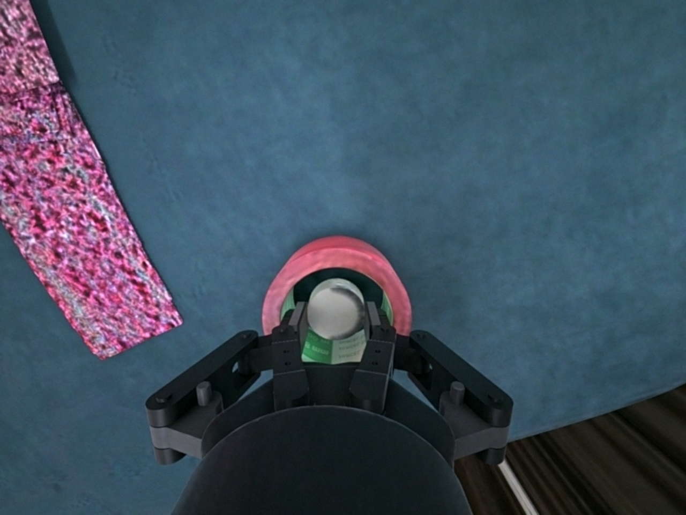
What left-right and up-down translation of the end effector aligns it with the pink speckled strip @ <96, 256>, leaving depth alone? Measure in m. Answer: 0.191 left; 0.034 up
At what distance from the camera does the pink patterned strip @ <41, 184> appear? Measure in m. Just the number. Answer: 0.211
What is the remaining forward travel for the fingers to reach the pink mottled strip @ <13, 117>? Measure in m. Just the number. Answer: 0.035
